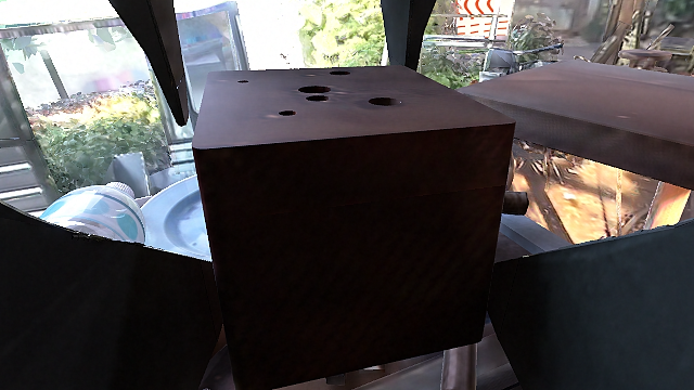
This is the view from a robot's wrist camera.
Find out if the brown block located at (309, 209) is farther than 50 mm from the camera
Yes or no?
Yes.
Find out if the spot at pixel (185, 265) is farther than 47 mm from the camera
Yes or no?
Yes.
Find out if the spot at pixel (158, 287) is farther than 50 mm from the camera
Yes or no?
Yes.
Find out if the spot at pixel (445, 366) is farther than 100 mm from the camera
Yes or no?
Yes.
